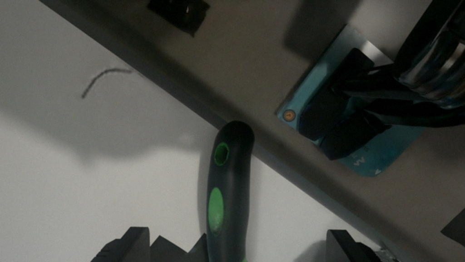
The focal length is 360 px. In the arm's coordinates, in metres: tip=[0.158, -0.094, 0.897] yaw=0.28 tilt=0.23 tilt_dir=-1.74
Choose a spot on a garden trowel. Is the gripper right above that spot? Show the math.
Garden trowel: at (237, 163)
Where the gripper would land: (273, 48)
Gap right in the image ≈ -0.009 m
Gap up in the image ≈ 0.002 m
Image right, in the arm's axes = (cos(yaw), sin(yaw)) = (cos(0.28), sin(0.28)) = (0.961, 0.276)
Image up, in the arm's axes = (-sin(yaw), cos(yaw)) = (-0.276, 0.961)
Move = gap right · image right + gap up · image up = -0.009 · (0.961, 0.276) + 0.002 · (-0.276, 0.961) = (-0.009, -0.001) m
Goal = tip + move = (0.158, -0.094) + (-0.009, -0.001) = (0.149, -0.095) m
Length of the move = √((-0.009)² + (-0.001)²) = 0.009 m
Lined up (within 0.02 m)? 0.009 < 0.02, so yes
